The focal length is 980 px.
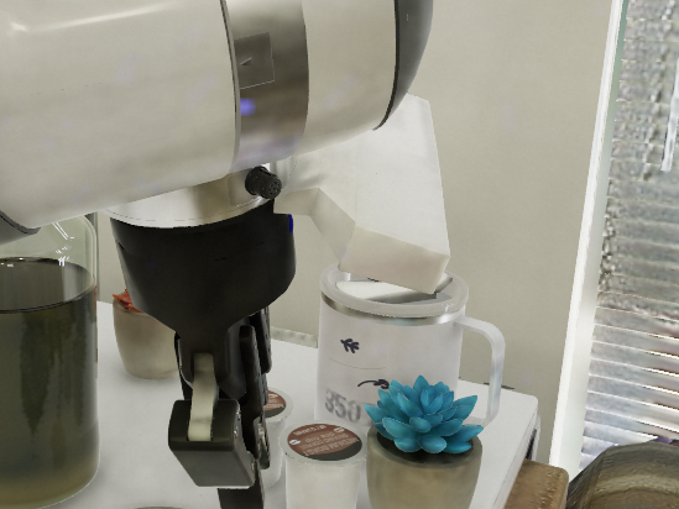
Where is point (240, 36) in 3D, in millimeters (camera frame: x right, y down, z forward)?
(-24, -53, 234)

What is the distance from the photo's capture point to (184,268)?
15.03 inches

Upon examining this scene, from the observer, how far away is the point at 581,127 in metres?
1.04

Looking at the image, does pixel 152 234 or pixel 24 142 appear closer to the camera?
pixel 24 142

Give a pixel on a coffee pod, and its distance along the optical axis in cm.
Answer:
(334, 452), 52.3 cm

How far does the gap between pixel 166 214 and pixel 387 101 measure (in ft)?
0.40

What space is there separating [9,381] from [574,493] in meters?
0.44

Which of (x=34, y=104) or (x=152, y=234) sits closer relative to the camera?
(x=34, y=104)

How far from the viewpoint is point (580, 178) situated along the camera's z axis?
41.38 inches

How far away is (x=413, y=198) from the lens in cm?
37.5

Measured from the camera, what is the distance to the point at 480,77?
1.06 metres

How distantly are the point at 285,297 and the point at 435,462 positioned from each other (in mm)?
717

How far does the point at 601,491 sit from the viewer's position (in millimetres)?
710

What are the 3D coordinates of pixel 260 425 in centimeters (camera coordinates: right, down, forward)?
(-4.0, 8.5, 49.1)

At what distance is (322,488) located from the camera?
519 millimetres

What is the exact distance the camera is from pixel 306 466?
516 millimetres

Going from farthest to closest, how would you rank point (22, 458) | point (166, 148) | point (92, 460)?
point (92, 460) → point (22, 458) → point (166, 148)

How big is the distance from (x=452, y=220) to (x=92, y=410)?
639mm

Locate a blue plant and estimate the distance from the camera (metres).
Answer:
(440, 457), 0.517 metres
